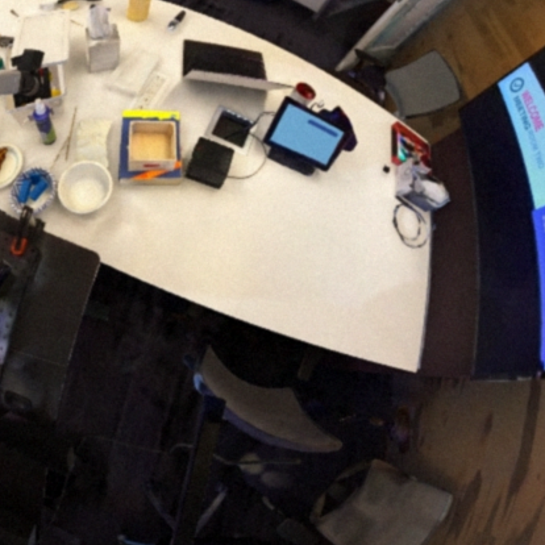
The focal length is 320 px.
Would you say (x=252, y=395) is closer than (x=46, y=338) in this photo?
No

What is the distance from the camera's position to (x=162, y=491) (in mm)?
1313

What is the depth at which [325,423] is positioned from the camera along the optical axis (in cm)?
132.3

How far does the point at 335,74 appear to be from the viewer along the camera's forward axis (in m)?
1.697

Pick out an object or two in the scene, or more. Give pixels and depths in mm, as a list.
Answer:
- chair (313, 481): 1254 mm
- white strip (144, 102): 877 mm

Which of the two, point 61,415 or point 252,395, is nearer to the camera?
point 252,395

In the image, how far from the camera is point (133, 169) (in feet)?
2.543

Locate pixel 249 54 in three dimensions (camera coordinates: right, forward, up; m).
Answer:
(-0.089, 1.089, 0.898)

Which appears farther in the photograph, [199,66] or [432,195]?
[432,195]

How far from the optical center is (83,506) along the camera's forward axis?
111.5 centimetres

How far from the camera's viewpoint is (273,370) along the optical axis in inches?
54.49

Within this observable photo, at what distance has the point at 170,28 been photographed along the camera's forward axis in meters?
0.965

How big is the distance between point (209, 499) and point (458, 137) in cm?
229.6

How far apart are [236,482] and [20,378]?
1.391 m

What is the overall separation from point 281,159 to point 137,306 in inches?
38.69

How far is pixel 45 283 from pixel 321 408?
47.16 inches

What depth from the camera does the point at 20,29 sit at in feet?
1.923

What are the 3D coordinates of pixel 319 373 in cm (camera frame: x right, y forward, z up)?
(28.0, 181.6, -60.3)
